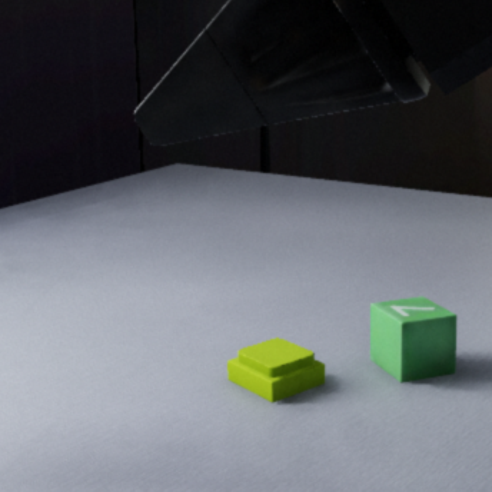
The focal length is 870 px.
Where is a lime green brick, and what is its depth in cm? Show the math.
Position in the image: (256, 371)
Edge pixels: (234, 383), (314, 356)
Apparent size = sqrt((314 - 234)^2 + (383 - 356)^2) = 84 px
Real size: about 3.8 cm
Depth = focal length * real size / apparent size = 870 * 3.8 / 84 = 39.4 cm
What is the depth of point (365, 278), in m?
0.55
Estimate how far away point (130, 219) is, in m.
0.72
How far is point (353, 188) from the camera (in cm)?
82.8
